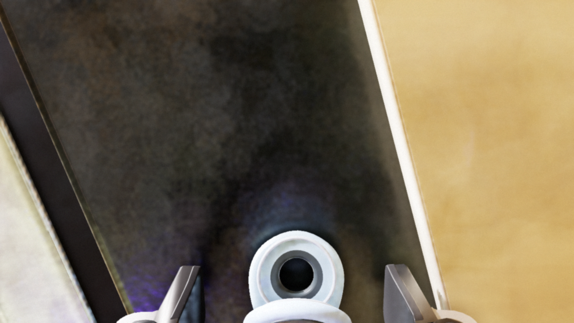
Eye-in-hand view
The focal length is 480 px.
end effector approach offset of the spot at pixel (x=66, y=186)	0.4 in
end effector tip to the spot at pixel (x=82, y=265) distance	3.2 in
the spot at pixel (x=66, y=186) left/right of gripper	left
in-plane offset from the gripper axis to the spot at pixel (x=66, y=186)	left: 3.2 in, up: 1.3 in
